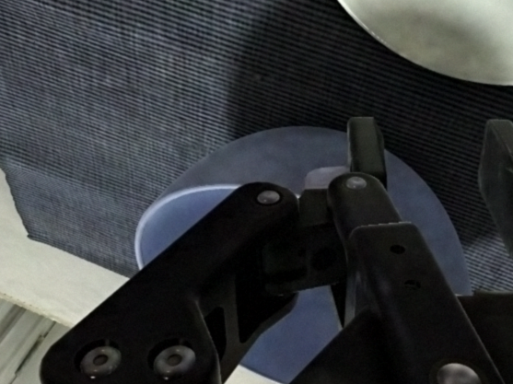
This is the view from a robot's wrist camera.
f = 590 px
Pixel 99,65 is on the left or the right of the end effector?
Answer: left
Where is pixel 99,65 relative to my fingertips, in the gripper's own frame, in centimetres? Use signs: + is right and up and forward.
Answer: (-14.3, -1.9, 13.2)
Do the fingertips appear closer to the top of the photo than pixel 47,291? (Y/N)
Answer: Y
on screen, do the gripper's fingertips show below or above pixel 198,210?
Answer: above
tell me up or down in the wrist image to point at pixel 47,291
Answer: down
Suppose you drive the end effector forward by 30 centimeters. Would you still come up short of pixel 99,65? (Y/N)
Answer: N
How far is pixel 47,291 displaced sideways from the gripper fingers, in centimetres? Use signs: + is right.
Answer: -26.9
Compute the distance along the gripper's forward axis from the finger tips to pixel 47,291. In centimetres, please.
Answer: 24.8
